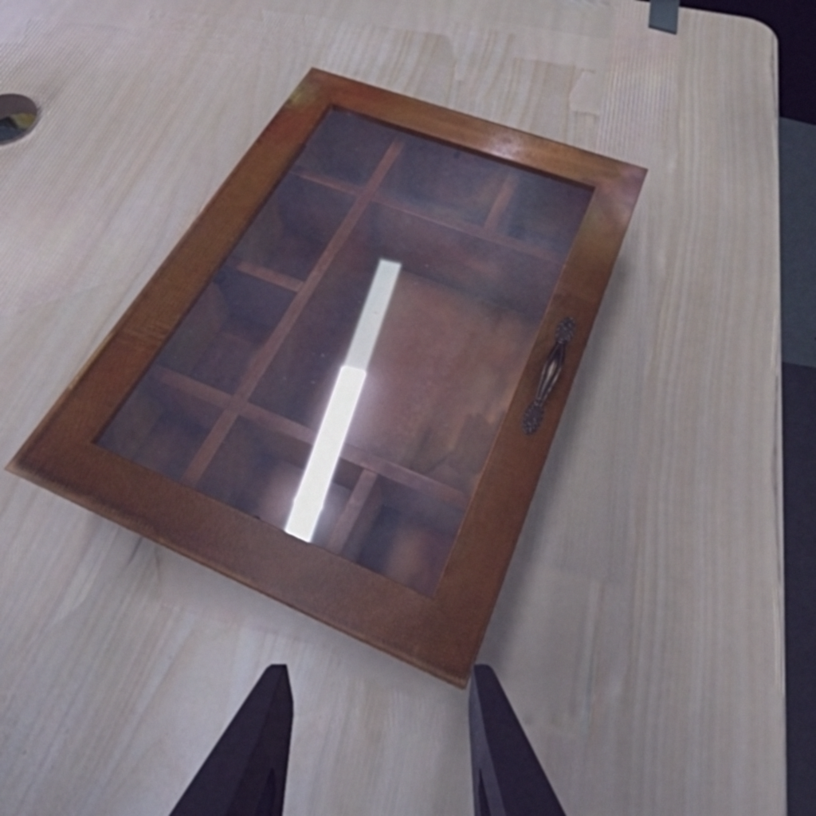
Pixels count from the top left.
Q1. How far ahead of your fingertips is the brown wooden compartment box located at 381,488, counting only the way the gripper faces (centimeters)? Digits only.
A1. 11.0

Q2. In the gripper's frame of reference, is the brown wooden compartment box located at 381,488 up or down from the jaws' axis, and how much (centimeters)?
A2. down: 4.6

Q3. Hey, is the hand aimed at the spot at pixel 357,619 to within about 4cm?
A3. No.

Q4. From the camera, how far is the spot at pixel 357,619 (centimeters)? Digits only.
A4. 19.6

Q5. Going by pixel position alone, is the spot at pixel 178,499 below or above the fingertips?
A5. Above.

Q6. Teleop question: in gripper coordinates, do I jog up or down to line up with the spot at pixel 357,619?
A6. down

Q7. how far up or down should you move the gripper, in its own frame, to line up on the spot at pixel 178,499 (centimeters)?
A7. down: 4.5

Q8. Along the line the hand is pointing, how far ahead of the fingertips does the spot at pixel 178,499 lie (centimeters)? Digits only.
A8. 10.3

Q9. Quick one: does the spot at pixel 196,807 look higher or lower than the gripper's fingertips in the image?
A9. Lower.

